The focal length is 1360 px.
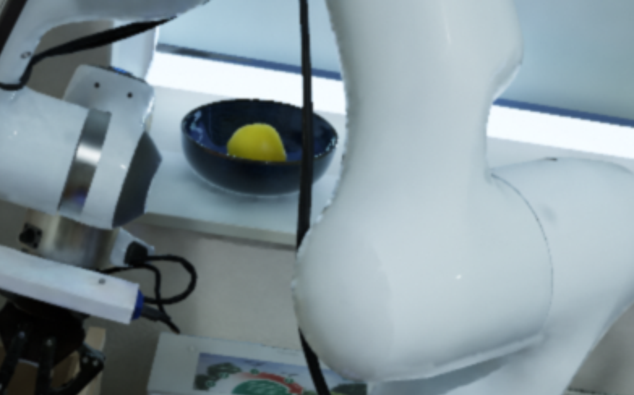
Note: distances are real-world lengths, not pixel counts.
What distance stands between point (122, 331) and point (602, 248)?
96.5 centimetres

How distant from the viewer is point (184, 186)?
163.0 centimetres

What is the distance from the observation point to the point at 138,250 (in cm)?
129.9

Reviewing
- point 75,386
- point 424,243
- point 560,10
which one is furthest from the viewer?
point 560,10

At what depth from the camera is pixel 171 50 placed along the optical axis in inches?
72.88

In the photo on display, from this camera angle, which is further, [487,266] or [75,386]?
[75,386]

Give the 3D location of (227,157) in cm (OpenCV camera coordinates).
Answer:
(-10.2, -4.5, 157.3)

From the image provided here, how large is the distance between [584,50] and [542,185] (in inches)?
42.54

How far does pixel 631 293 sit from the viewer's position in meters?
0.82

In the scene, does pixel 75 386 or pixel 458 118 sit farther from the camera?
pixel 75 386

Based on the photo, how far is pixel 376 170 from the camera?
2.468ft

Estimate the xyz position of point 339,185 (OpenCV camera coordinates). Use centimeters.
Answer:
(1.3, -0.7, 77.2)

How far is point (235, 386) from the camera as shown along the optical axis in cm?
157.1

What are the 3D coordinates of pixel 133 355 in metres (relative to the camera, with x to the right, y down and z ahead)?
(-0.224, 0.193, 1.669)

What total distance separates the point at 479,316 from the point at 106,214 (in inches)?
19.30

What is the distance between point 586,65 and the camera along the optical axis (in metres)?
1.84

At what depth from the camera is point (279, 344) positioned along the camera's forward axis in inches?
65.31

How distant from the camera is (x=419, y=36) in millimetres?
765

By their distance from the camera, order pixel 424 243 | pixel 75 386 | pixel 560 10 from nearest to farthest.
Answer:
pixel 424 243, pixel 75 386, pixel 560 10

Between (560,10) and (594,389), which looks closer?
(594,389)

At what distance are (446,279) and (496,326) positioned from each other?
0.05m

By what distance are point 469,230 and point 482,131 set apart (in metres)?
0.06

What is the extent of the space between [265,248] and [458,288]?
884mm
